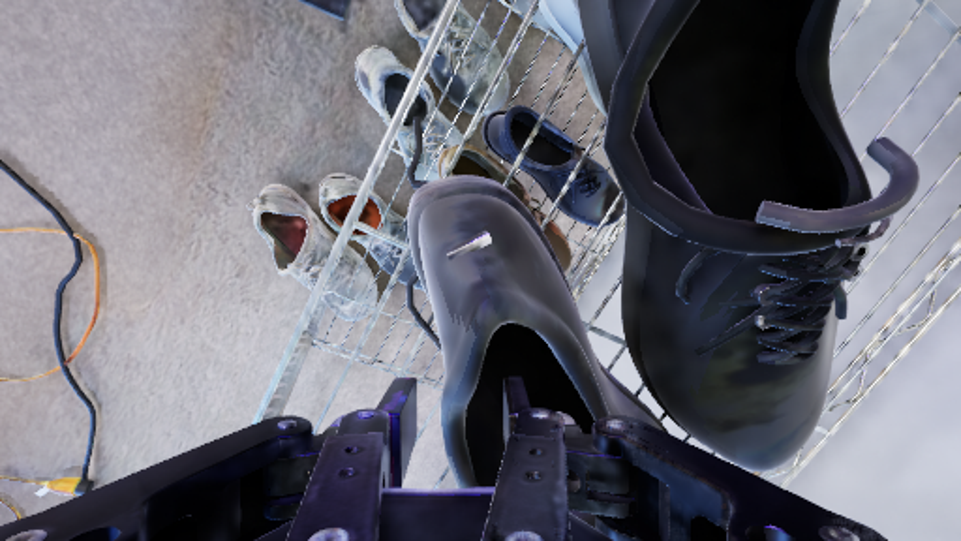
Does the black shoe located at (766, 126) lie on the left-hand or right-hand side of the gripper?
right
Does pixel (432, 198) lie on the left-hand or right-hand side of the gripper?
left
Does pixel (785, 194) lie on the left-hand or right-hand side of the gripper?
right
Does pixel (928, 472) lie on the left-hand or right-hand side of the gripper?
right
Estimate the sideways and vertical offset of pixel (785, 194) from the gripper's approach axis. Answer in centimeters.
right: 15.8, up: 8.6
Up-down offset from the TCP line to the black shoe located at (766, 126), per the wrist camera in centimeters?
up: 11.4
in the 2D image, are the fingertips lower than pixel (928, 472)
no
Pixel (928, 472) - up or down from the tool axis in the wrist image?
down
